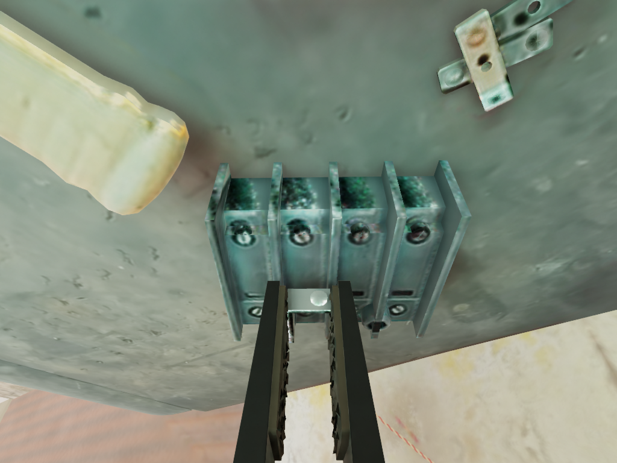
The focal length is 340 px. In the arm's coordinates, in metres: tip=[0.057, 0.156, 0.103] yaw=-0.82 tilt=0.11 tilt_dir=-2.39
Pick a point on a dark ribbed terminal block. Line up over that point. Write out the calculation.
Dark ribbed terminal block: at (329, 229)
Going straight down, the gripper lands at: (308, 269)
Offset right in the image: about 0.008 m
Offset up in the image: about 0.019 m
Image right, in the arm's axes = (cos(yaw), sin(yaw)) = (cos(-0.82), sin(-0.82)) = (0.682, -0.731)
Image up, in the arm's axes = (-sin(yaw), cos(yaw)) = (0.731, 0.682)
Move = offset right * image right + offset up * image up = 0.008 * (0.682, -0.731) + 0.019 * (0.731, 0.682) = (0.019, 0.007) m
Goal = tip + move = (0.057, 0.156) + (0.019, 0.007) = (0.076, 0.163) m
Length of the move = sqrt(0.019^2 + 0.007^2) = 0.02025 m
Lined up before the move (within 0.02 m)? 0.02025 >= 0.02, so no
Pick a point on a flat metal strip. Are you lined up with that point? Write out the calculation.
Flat metal strip: at (534, 36)
Going straight down, the gripper lands at: (308, 269)
Offset right in the image: about 0.060 m
Offset up in the image: about 0.075 m
Image right, in the arm's axes = (cos(yaw), sin(yaw)) = (cos(-0.82), sin(-0.82)) = (0.682, -0.731)
Image up, in the arm's axes = (-sin(yaw), cos(yaw)) = (0.731, 0.682)
Move = offset right * image right + offset up * image up = 0.060 * (0.682, -0.731) + 0.075 * (0.731, 0.682) = (0.096, 0.007) m
Goal = tip + move = (0.057, 0.156) + (0.096, 0.007) = (0.153, 0.163) m
Length of the move = sqrt(0.096^2 + 0.007^2) = 0.096 m
Lined up (within 0.02 m)? 0.096 >= 0.02, so no
